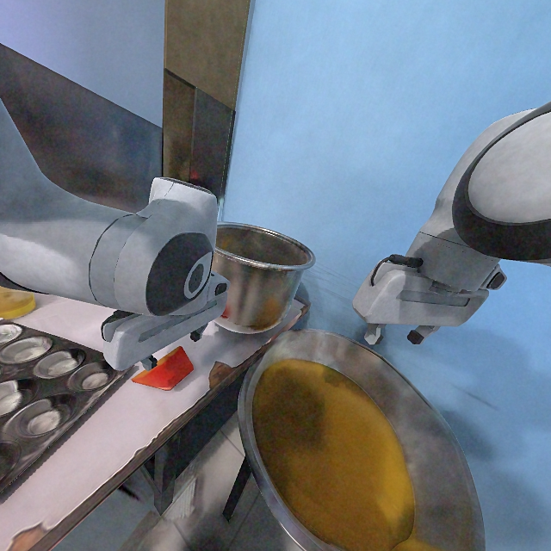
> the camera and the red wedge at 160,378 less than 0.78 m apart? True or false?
true
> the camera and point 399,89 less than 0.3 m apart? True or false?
false
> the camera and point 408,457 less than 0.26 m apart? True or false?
false
